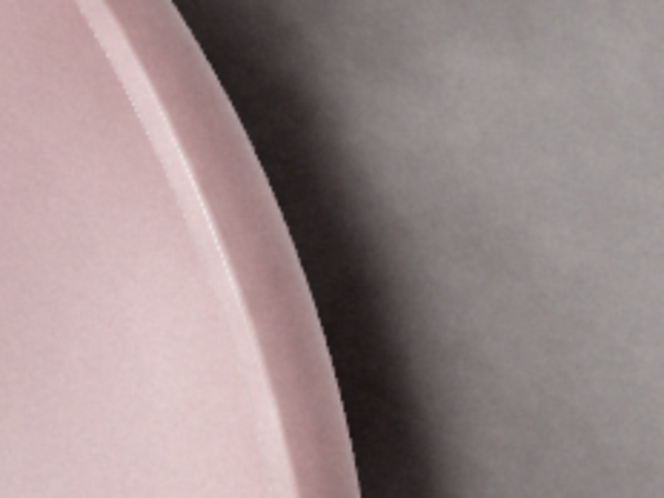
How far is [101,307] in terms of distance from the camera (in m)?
0.231

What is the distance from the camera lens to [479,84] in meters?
0.214

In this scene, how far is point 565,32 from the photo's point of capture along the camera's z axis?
0.206m

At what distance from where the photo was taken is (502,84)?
8.35 inches

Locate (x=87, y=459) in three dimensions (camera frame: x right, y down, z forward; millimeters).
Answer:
(-27, 24, 238)

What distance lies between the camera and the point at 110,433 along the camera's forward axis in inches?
9.23

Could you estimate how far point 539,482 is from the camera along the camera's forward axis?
0.221 meters

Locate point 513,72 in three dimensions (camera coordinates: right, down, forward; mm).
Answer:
(18, -18, 211)

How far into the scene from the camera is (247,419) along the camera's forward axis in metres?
0.219

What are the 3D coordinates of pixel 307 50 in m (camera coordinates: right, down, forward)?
(-0.003, -0.021, 0.226)

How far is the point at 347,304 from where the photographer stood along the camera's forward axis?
0.231 m

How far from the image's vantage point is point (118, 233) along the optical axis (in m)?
0.226
